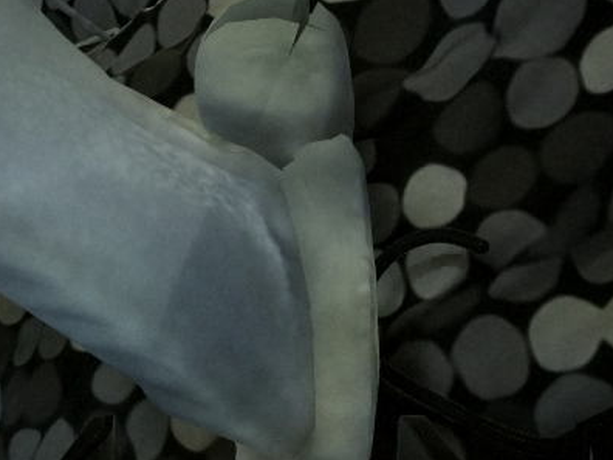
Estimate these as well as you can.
Question: If I'm looking through this camera, how far away is point (x=39, y=366)?
Answer: From where the picture was taken, point (x=39, y=366) is about 35 cm away.

Question: When you look at this picture and think about how far things are from the camera, which would you say is nearer, the black coat hanger at (x=581, y=459) or point (x=260, y=291)?
Answer: In this photo, of the black coat hanger at (x=581, y=459) and point (x=260, y=291), the one closer to the camera is point (x=260, y=291).

Question: Estimate depth: point (x=531, y=208).
Answer: Point (x=531, y=208) lies at roughly 25 cm from the camera.

Question: What distance is there between the black coat hanger at (x=581, y=459) and point (x=508, y=84)?
Answer: The real-world distance between the black coat hanger at (x=581, y=459) and point (x=508, y=84) is approximately 15 cm.

